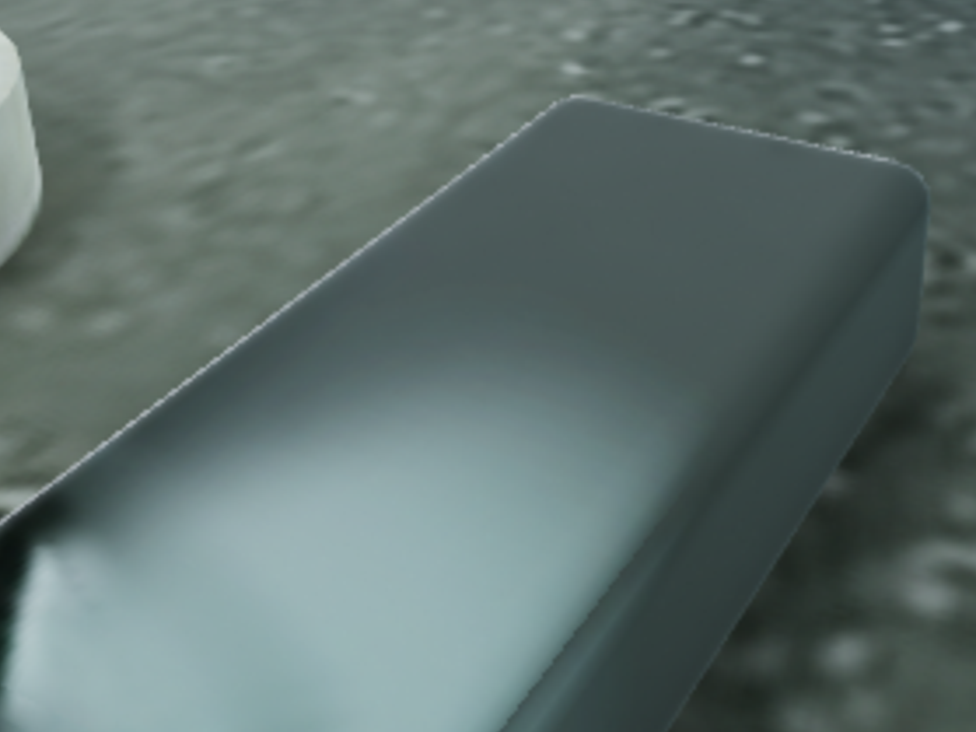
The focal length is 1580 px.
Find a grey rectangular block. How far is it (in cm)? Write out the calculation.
Location: (596, 404)
Edge pixels: (206, 368), (696, 683)
Apparent span = √((696 − 206)² + (683 − 368)²) = 583 px
Real span ≈ 5.5 cm
Depth = focal length × real span / apparent span = 1580 × 5.5 / 583 = 14.9 cm
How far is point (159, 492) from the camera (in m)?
0.137
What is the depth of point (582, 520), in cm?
13.2
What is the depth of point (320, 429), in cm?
14.4
